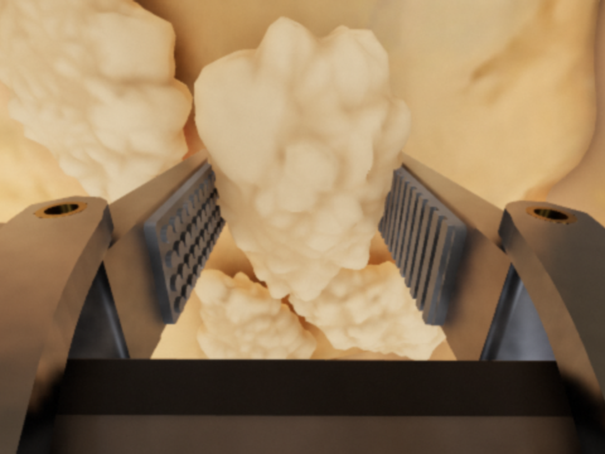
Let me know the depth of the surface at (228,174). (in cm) Approximately 8.2 centimeters.
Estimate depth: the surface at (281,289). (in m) Approximately 0.122 meters.
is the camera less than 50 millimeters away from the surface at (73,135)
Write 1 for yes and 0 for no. 0
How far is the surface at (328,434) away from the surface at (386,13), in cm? Somewhere around 13.2 centimeters.
